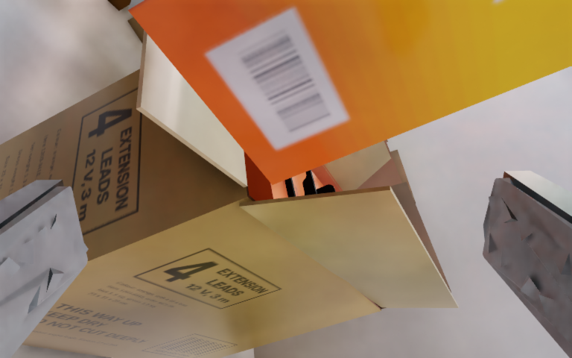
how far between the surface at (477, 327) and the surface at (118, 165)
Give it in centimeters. approx. 39.6 centimetres
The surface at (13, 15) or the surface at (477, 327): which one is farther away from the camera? the surface at (477, 327)
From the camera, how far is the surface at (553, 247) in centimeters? approx. 5.3 centimetres
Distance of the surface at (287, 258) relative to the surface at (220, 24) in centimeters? approx. 16.1 centimetres
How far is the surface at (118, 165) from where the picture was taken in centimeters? approx. 20.4 centimetres
